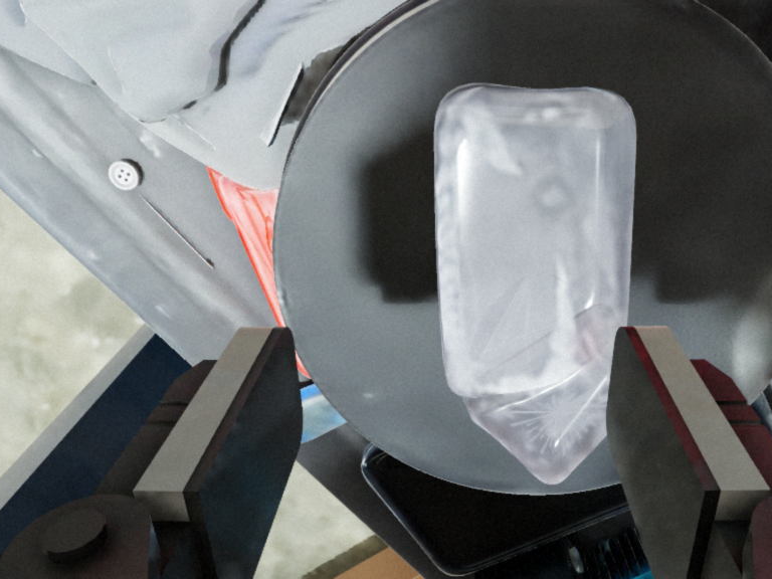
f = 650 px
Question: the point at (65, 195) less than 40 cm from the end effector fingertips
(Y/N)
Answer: Y.

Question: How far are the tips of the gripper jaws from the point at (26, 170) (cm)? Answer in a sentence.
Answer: The point at (26, 170) is located 23.7 cm from the end effector's fingertips.

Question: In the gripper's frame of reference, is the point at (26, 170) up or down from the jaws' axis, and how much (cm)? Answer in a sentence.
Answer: The up/down offset of the point at (26, 170) from the tool axis, in gripper coordinates, is 1.1 cm down.

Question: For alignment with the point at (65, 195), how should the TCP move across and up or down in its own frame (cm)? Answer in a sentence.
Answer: The sideways and vertical offset from the gripper's axis to the point at (65, 195) is 15.6 cm to the left and 2.1 cm down.

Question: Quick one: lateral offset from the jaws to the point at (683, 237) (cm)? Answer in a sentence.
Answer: To be in line with the point at (683, 237), the fingertips should slide 4.6 cm to the right.

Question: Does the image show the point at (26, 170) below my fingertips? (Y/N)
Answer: N.

